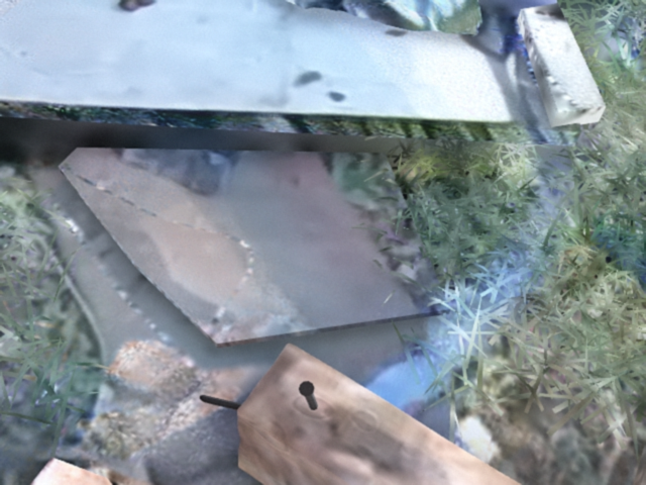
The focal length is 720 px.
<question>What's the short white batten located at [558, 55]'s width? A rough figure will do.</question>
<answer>I'd put it at 0.03 metres.</answer>
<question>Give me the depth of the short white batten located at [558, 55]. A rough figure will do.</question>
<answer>Around 0.39 metres.</answer>
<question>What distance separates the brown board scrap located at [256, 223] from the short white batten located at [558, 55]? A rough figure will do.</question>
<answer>Roughly 0.19 metres.</answer>
